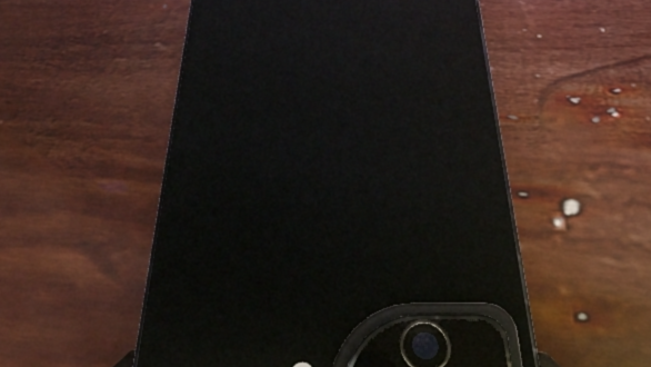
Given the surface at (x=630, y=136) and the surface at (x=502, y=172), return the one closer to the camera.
Going with the surface at (x=502, y=172).
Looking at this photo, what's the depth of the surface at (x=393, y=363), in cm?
8.0 cm.
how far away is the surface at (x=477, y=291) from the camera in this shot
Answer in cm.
8.8 cm from the camera.
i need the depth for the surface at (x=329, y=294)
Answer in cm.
Its depth is about 8.8 cm.
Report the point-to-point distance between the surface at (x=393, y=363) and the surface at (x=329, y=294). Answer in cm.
About 1.7 cm.
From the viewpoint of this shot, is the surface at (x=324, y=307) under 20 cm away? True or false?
True
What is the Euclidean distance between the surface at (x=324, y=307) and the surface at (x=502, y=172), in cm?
Approximately 4.5 cm.
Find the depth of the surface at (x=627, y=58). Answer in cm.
Estimated at 17.4 cm.
